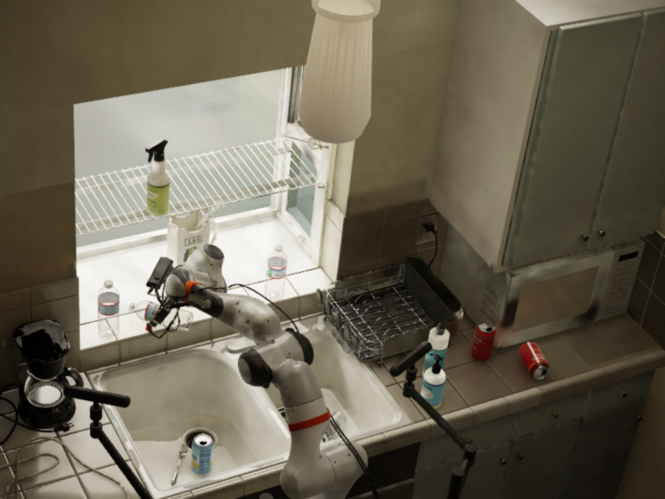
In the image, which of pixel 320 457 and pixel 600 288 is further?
pixel 600 288

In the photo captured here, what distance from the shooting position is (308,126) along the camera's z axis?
3.173 m

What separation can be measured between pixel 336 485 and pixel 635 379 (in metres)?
1.331

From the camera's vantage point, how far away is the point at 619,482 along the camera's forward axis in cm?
494.6

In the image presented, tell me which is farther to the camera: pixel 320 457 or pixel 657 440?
pixel 657 440

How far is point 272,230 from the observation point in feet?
15.634

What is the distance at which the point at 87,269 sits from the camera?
14.777 ft

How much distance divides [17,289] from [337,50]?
1.397 meters

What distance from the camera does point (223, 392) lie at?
4433 mm

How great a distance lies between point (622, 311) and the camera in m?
4.695

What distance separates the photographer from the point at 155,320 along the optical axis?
4243 millimetres

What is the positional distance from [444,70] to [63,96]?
3.936ft

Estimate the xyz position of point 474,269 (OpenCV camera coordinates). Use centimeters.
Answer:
(46.0, 6.6, 451.9)

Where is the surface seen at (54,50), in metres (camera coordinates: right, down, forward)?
(-0.711, -0.507, 3.570)

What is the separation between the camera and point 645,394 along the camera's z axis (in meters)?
4.693

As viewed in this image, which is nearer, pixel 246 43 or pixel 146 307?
pixel 246 43

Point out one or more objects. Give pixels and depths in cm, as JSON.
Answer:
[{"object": "black coffee maker", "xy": [52, 344], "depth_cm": 397.2}, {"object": "wire shelf", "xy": [83, 226], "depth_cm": 416.9}, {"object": "cord", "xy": [16, 466], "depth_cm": 386.0}, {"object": "dish rack cutlery holder", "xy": [440, 296], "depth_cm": 454.9}, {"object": "cupboard door", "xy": [577, 73], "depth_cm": 388.0}]

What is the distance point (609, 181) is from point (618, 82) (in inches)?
14.09
